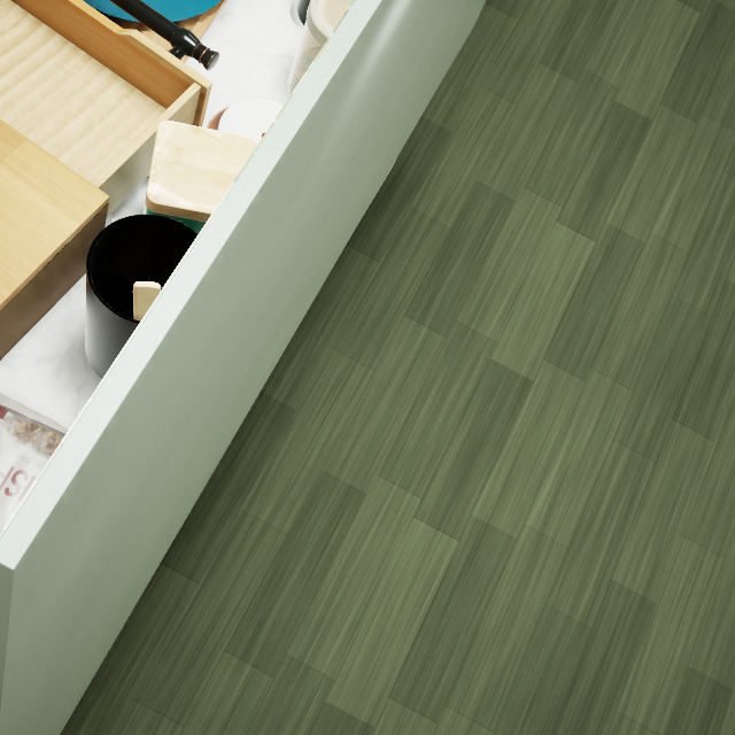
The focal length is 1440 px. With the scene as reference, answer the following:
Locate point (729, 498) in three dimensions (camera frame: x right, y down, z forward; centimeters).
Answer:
(69.5, 25.2, 277.0)

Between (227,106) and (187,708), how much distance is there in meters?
1.038

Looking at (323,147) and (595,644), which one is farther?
(595,644)

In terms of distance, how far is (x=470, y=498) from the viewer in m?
2.633

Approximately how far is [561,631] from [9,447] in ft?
4.407

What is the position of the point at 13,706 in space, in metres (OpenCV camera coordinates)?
(-0.301, 0.289, 1.229)

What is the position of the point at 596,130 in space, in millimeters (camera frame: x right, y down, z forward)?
(495, -513, 3125)

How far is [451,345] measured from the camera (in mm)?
2778

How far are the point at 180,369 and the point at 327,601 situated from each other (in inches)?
54.81

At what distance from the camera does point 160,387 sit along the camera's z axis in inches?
42.63

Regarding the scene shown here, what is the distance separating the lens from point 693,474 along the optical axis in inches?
109.26

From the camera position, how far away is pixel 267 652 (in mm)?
2407

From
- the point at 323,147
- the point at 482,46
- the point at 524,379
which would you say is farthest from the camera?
the point at 482,46

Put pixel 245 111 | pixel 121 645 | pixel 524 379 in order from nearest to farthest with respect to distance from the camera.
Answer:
pixel 245 111 → pixel 121 645 → pixel 524 379

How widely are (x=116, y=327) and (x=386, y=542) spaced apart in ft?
3.945

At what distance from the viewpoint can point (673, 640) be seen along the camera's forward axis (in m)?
2.601

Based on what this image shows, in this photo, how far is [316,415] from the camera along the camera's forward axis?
8.648 feet

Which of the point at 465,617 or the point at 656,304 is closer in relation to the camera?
the point at 465,617

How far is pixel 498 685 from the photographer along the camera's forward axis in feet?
8.137

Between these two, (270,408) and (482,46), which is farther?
(482,46)

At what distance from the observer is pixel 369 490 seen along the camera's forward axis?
8.501 ft

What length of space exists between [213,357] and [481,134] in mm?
1824

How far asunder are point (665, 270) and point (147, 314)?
2.156 metres
